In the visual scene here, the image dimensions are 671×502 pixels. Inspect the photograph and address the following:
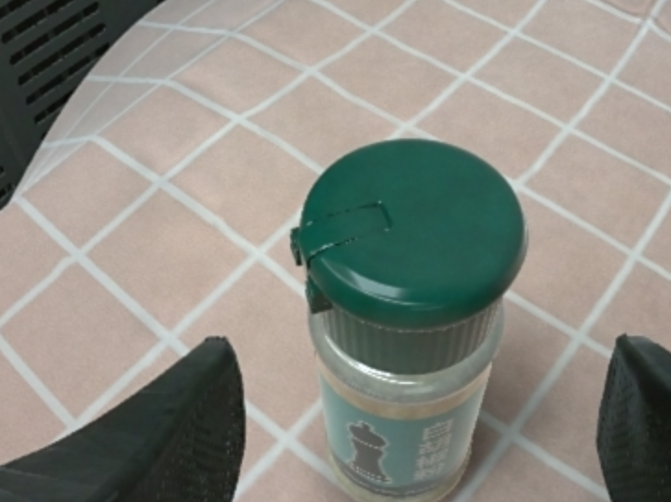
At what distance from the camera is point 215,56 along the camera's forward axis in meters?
0.297

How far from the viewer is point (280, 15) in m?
0.313

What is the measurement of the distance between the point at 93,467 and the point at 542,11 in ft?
0.958

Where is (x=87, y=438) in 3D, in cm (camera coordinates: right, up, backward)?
(-3.0, -2.3, -8.3)

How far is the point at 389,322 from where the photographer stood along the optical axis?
4.15 inches

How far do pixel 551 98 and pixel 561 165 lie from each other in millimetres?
36

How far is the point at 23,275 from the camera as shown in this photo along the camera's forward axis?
0.233 m

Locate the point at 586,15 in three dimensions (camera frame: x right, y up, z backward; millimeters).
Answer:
(113, 105, -303)

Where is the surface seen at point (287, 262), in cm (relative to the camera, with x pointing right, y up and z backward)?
(-1.5, -0.4, -23.0)

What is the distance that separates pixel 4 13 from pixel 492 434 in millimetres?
373

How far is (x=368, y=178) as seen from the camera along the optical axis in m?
0.116

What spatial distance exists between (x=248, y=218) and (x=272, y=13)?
0.121 metres

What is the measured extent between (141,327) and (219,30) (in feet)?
0.511

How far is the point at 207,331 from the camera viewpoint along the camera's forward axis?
218 millimetres

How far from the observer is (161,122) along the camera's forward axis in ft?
0.895

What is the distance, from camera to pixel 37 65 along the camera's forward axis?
1.458 feet

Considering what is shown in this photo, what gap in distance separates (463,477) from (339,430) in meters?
0.053

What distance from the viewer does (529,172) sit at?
252mm
